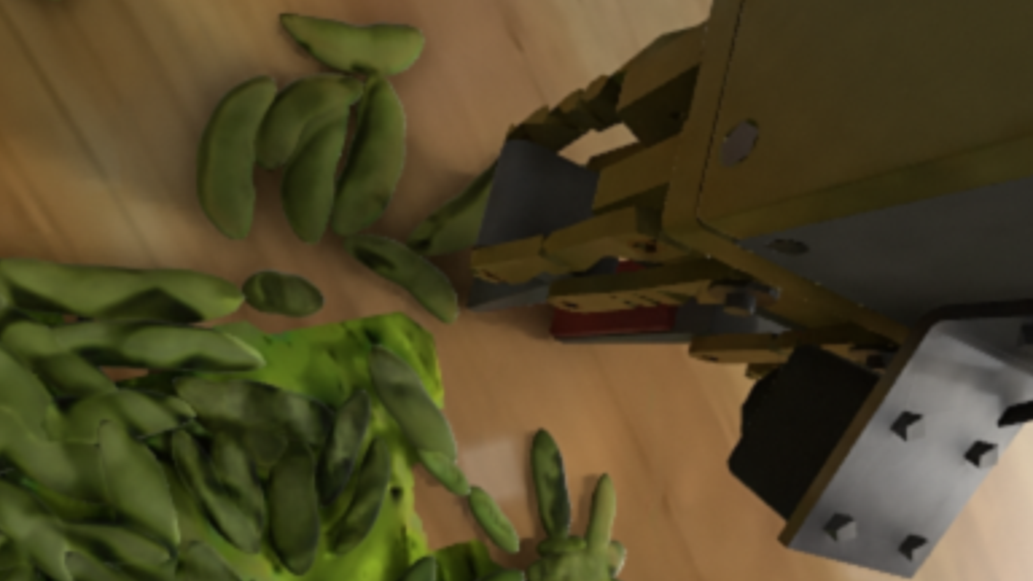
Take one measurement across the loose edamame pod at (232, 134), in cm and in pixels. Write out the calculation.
Physical size ~ 4.1 cm
Endpoints: (215, 228), (243, 81)
Size in pixels = sqrt((243 - 215)**2 + (228 - 81)**2) = 150 px
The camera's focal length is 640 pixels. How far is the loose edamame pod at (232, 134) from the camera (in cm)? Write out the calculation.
Depth = focal length * physical size / size in pixels = 640 * 4.1 / 150 = 17.5 cm
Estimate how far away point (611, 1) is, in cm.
23.0
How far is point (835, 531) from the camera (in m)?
0.085
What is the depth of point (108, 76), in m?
0.167
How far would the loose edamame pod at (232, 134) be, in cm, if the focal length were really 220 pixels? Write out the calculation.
Depth = focal length * physical size / size in pixels = 220 * 4.1 / 150 = 6.0 cm
